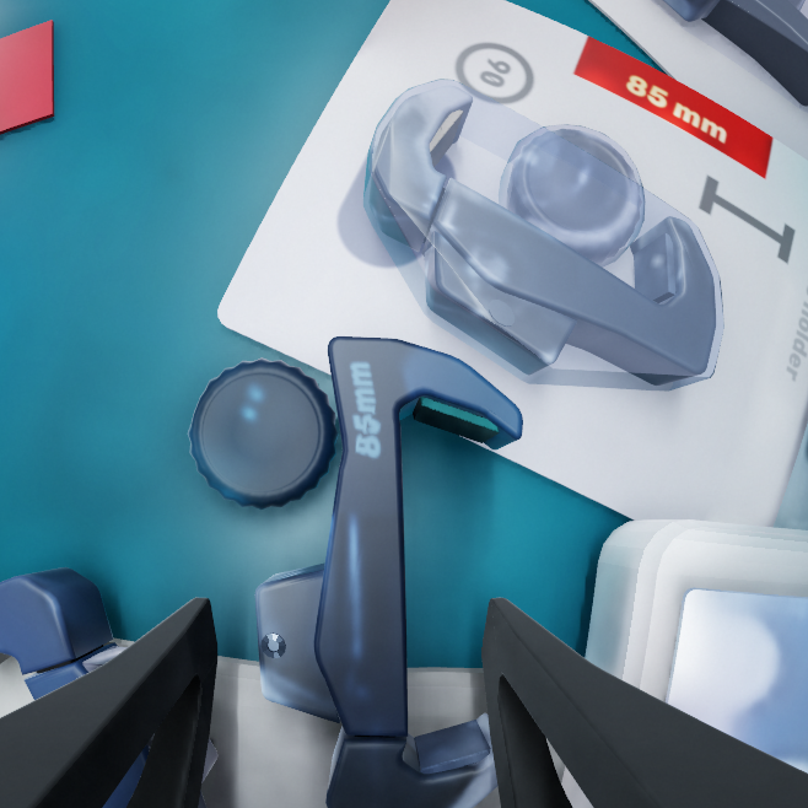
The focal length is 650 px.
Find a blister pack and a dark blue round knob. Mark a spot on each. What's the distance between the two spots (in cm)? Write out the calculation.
Blister pack: pixel (620, 244), depth ≈ 12.4 cm
Dark blue round knob: pixel (262, 445), depth ≈ 13.5 cm
Gap in the image plane ≈ 8.6 cm
Depth gap = 13.5 - 12.4 = 1.1 cm
Straight-line distance = sqrt(gap in the image plane^2 + depth gap^2) = sqrt(8.6^2 + 1.1^2) = 8.7 cm
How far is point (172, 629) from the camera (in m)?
0.095
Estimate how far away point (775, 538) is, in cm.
10.1
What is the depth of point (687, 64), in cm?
15.3
